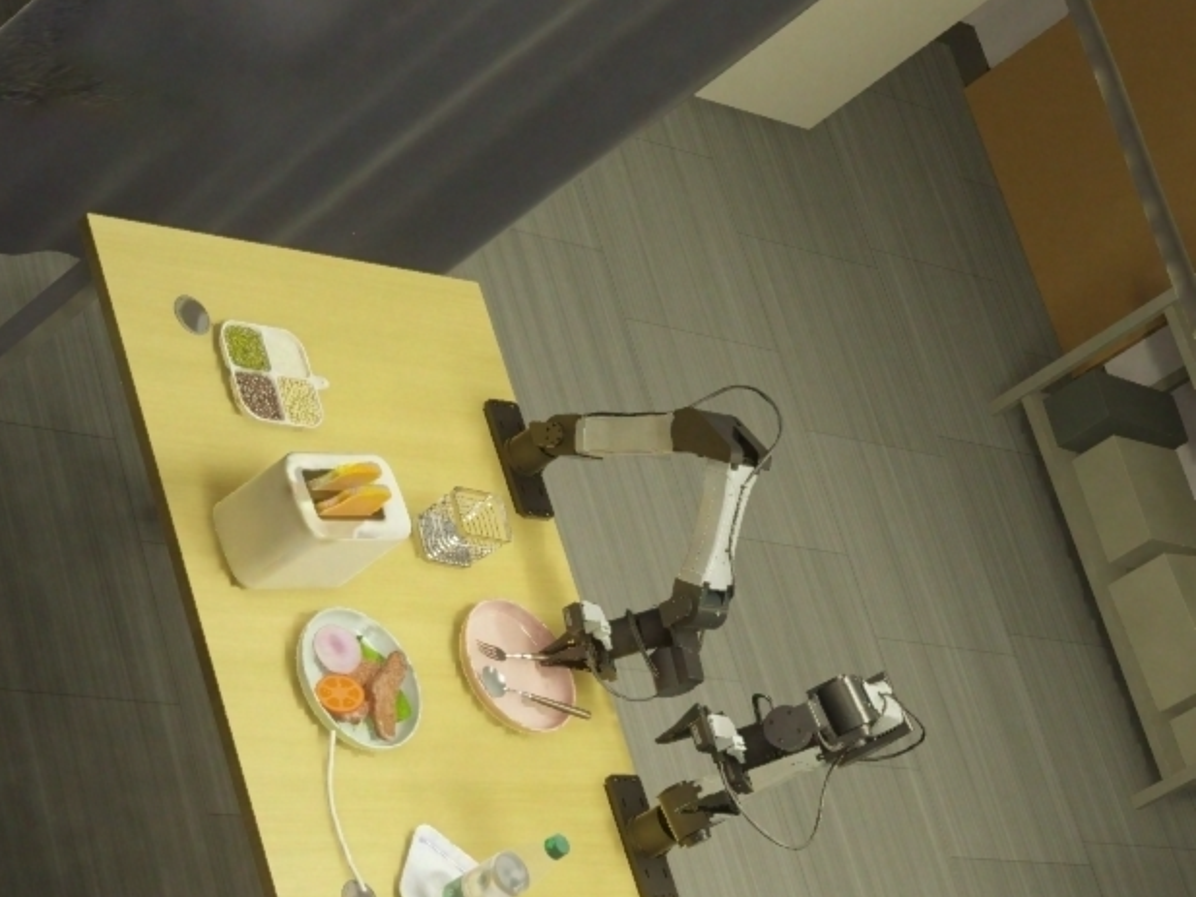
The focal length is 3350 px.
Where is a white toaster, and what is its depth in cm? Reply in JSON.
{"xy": [252, 525], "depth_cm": 446.3}
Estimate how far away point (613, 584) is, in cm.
634.0
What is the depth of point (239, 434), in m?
4.653
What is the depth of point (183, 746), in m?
5.346
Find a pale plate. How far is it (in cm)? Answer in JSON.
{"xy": [365, 628], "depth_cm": 462.1}
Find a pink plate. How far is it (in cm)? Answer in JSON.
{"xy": [526, 713], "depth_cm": 479.0}
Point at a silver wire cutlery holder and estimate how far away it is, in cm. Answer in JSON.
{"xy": [437, 551], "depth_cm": 481.8}
